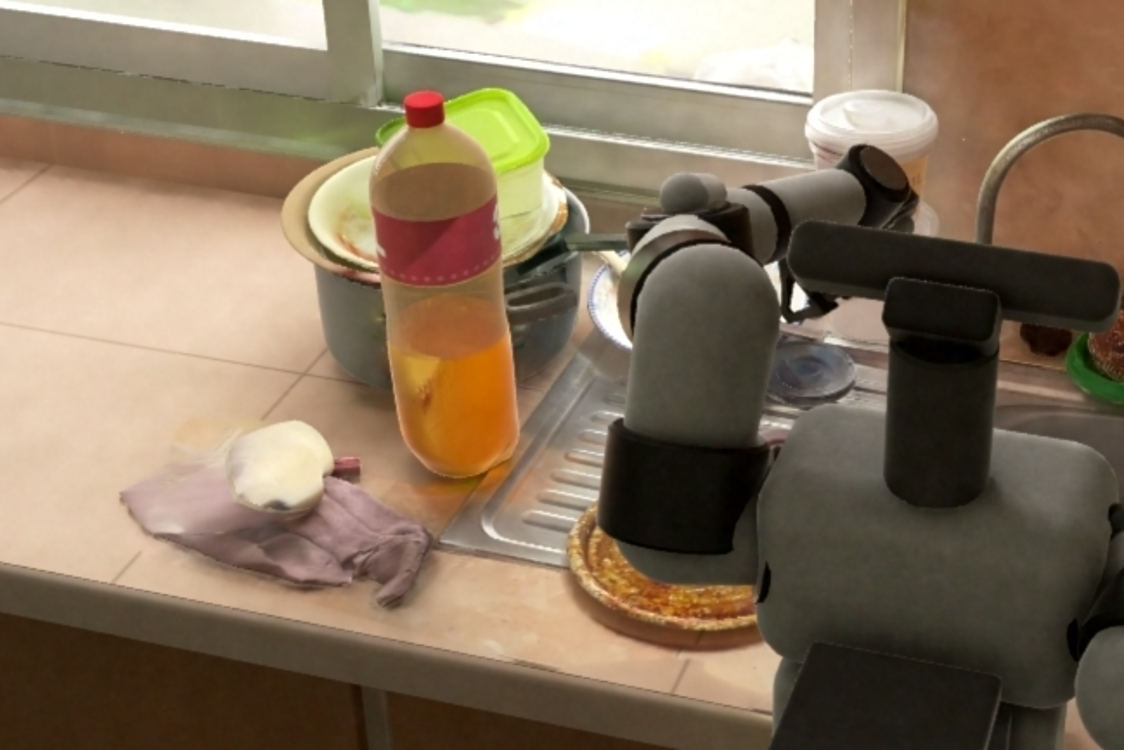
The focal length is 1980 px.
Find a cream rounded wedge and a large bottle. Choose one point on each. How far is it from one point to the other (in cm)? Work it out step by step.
Cream rounded wedge: pixel (258, 475), depth: about 165.5 cm
Large bottle: pixel (470, 380), depth: about 169.7 cm
Offset across the image: about 18.5 cm
Depth offset = 169.7 - 165.5 = 4.2 cm
Distance = sqrt(offset across the image^2 + depth offset^2) = sqrt(18.5^2 + 4.2^2) = 19.0 cm
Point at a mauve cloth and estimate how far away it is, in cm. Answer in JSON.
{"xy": [271, 543], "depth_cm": 166.5}
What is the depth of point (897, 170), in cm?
165.0
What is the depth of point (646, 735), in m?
1.547
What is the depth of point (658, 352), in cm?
111.5
